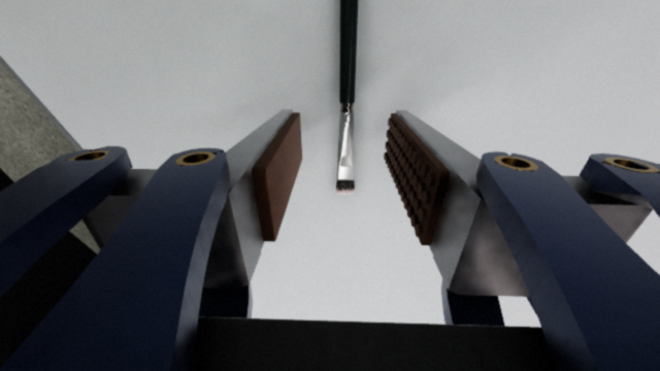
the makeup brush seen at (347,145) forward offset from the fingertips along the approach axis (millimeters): 19
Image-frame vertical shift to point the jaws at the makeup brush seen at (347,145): down
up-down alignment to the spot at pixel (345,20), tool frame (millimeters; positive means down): -42
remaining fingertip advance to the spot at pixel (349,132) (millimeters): 19
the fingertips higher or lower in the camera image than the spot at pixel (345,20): lower
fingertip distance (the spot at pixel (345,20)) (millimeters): 47
